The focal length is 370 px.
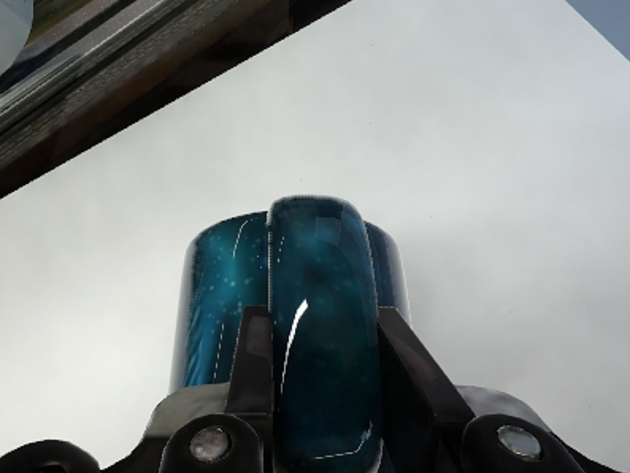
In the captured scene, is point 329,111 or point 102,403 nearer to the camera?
point 102,403

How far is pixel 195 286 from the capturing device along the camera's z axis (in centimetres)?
12.9

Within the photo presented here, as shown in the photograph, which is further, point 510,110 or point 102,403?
point 510,110

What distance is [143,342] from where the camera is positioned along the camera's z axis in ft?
0.719

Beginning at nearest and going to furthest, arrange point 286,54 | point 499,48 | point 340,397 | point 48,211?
point 340,397, point 48,211, point 286,54, point 499,48

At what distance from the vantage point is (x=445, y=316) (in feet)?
0.820

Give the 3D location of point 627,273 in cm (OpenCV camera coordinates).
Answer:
(20.4, 2.6, 27.5)

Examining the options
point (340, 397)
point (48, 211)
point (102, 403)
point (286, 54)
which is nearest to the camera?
point (340, 397)

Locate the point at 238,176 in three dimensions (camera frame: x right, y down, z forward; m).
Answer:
(-0.056, -0.041, 0.258)

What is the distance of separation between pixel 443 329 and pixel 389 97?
17.1cm

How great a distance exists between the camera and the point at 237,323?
0.113m

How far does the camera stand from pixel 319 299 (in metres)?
0.080

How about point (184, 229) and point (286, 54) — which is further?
point (286, 54)

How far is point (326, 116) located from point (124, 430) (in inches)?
9.73

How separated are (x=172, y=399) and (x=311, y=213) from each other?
0.052 m

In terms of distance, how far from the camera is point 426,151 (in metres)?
0.282

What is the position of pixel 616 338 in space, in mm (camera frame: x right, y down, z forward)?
(189, 66, 261)

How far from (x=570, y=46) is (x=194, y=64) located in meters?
0.327

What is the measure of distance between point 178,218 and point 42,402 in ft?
0.456

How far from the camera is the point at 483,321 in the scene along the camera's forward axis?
25.2 cm

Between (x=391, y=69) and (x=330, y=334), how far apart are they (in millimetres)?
270

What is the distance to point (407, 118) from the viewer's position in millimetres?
288

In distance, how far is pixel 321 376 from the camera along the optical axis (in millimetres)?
75
